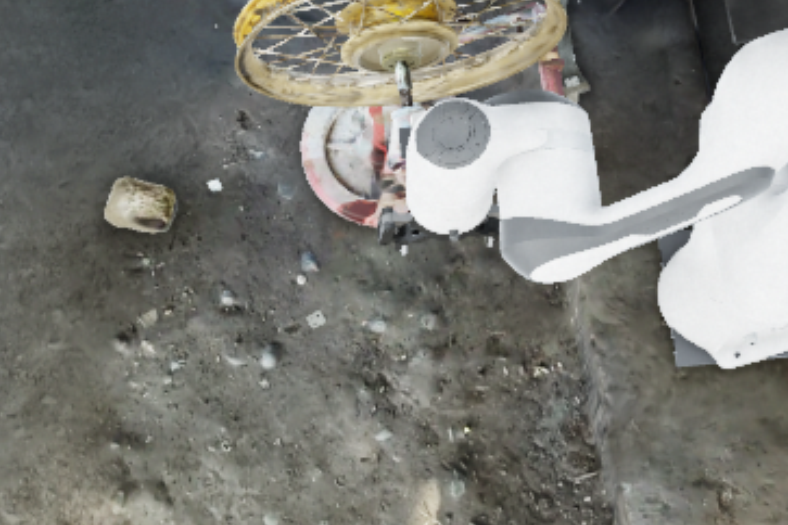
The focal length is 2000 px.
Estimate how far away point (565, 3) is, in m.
2.584
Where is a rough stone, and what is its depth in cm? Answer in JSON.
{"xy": [144, 198], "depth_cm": 260.2}
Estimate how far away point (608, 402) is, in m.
2.438
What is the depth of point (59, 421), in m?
2.588
